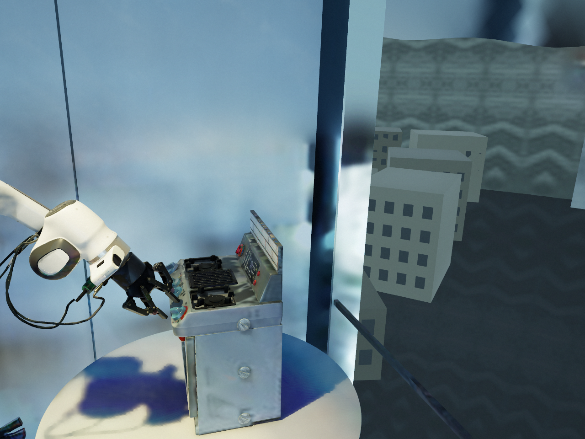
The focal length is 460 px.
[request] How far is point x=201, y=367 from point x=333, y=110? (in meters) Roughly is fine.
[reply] approximately 1.3 m
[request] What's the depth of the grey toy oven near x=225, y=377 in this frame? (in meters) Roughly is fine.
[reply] approximately 1.2 m
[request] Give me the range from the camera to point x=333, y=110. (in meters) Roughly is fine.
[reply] approximately 2.1 m
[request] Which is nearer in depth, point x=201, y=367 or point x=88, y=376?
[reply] point x=201, y=367
